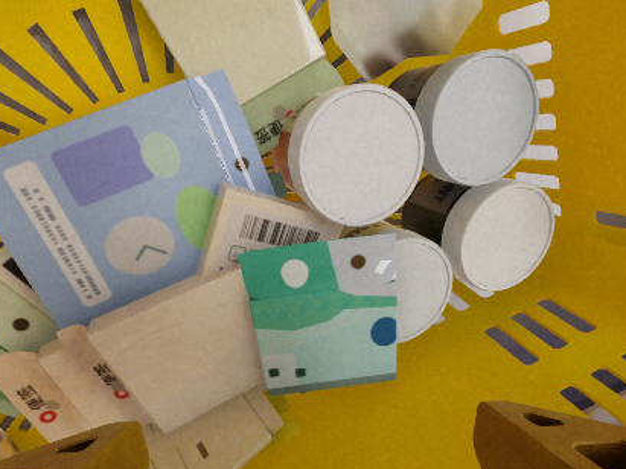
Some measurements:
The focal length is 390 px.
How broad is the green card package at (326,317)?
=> 6.2 centimeters.
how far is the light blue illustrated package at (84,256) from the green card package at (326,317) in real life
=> 10.4 centimeters.
